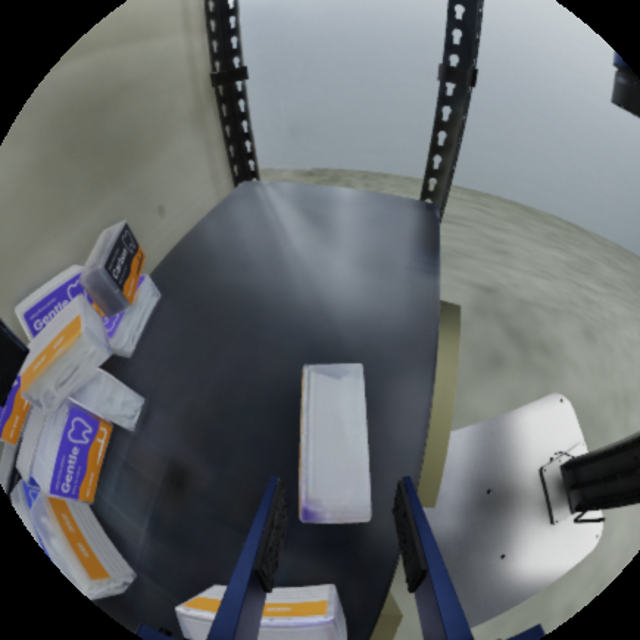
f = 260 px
Q: Which object lies further away from the lens, the white box at 334,424 or the spot at 440,414?
A: the spot at 440,414
Q: Let me know the depth of the spot at 489,422.
A: about 49.7 cm
Q: Give me the depth of the spot at 359,395.
A: about 13.2 cm
Q: I'd like the distance from the camera to the spot at 483,467.
A: about 43.9 cm
Q: Under 20 cm from the camera, the spot at 339,420?
A: yes
